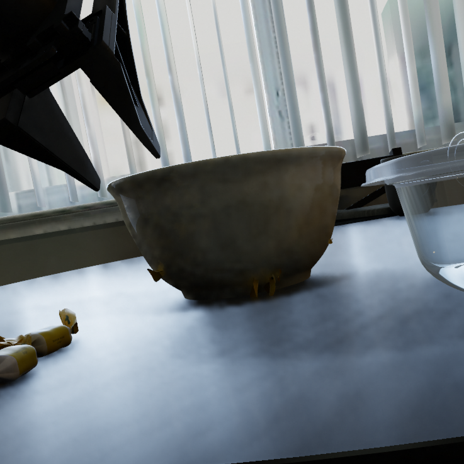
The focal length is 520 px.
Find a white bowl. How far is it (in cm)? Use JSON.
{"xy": [181, 227], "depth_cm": 29.7}
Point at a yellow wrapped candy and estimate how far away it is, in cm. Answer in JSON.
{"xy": [11, 361], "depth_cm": 19.9}
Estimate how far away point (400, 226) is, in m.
0.702
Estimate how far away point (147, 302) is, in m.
0.367
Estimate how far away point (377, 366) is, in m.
0.154
